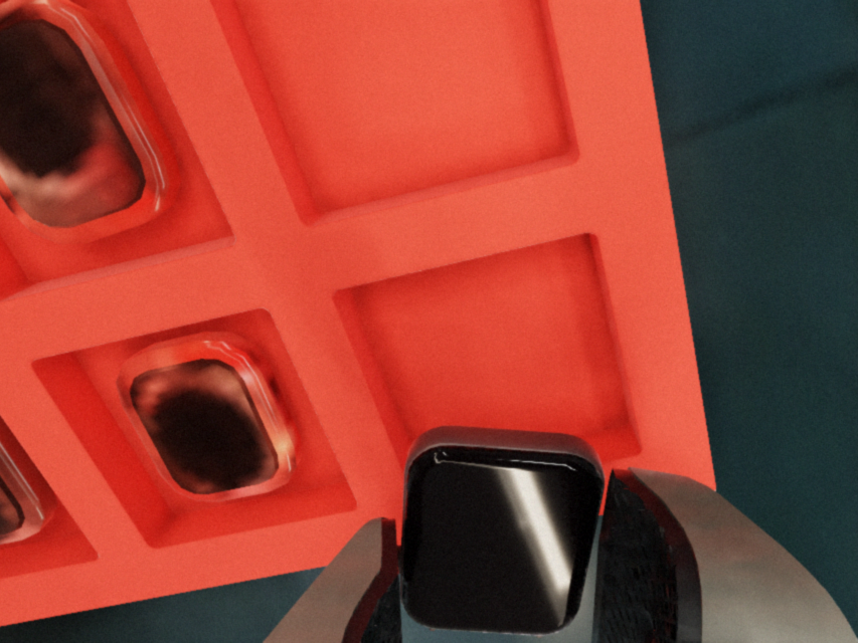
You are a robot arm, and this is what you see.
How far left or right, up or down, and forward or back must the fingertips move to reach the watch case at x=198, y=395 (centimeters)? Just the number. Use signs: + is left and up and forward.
(+6.3, +1.7, +2.2)
